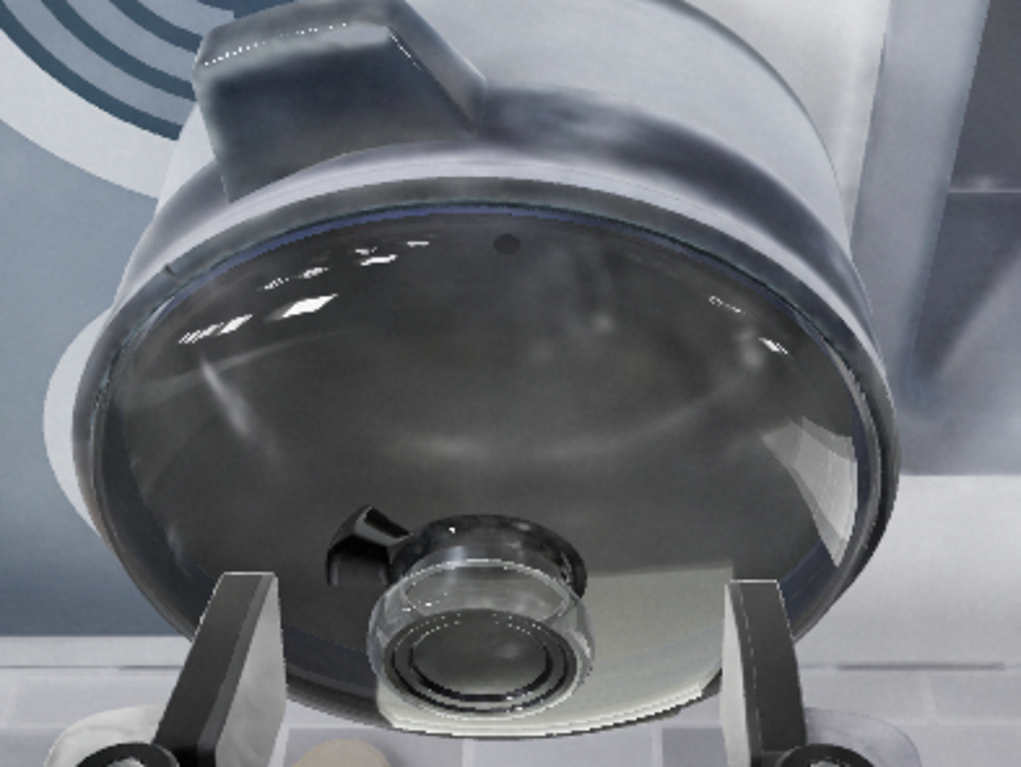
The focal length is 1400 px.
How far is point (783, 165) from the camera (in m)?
0.205
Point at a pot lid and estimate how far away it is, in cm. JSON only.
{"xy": [570, 388], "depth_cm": 17.6}
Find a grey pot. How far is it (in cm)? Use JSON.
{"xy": [557, 22], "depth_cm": 20.0}
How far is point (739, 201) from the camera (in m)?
0.184
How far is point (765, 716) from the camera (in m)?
0.156
